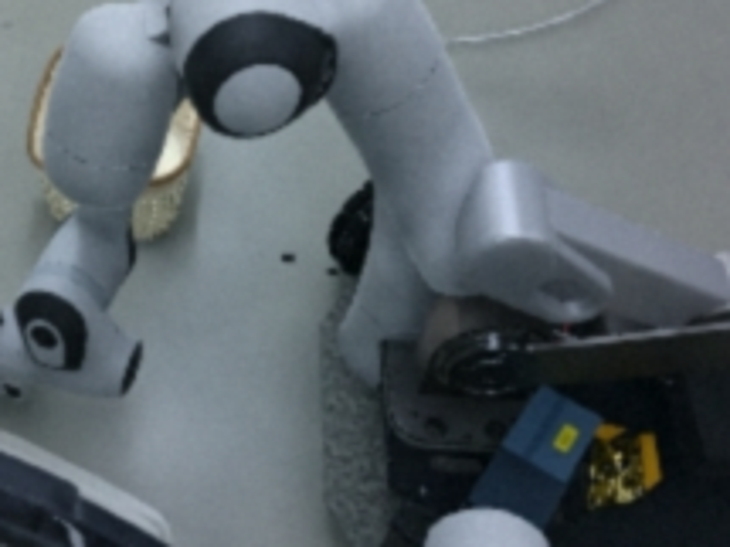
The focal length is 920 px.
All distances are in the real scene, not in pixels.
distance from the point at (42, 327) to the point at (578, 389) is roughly 64cm
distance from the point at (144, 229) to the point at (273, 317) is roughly 23cm
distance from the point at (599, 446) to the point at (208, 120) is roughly 62cm
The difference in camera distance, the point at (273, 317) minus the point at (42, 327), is 36cm.
